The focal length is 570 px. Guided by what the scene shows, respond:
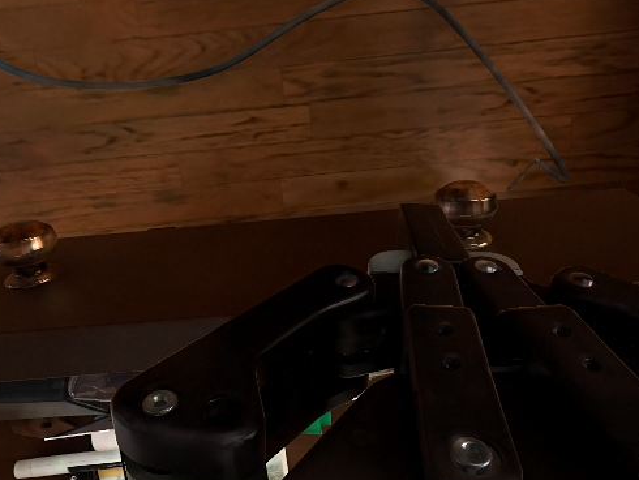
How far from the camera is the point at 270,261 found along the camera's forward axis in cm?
24.4

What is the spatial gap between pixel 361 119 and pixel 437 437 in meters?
0.756

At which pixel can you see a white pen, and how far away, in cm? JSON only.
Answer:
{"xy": [22, 467], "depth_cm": 29.4}

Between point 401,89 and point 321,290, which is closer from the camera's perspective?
point 321,290

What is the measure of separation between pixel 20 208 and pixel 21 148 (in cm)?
9.1

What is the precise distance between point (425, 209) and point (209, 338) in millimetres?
82

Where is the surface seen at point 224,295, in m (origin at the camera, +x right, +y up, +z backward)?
(-0.036, -0.021, -0.217)

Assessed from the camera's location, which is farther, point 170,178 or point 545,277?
point 170,178

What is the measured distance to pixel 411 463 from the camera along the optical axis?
0.079 metres

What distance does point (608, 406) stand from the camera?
80mm

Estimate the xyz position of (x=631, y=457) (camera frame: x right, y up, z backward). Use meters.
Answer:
(0.039, -0.027, -0.072)

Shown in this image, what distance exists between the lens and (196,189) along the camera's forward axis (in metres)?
0.837

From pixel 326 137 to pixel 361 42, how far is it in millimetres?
135

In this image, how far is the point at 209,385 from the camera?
0.290 ft

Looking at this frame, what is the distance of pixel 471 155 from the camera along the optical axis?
82.6 centimetres

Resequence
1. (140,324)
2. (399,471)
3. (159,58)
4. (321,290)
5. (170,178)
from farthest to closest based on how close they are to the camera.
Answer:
(170,178), (159,58), (140,324), (321,290), (399,471)

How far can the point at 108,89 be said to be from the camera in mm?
762

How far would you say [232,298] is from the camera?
0.214 m
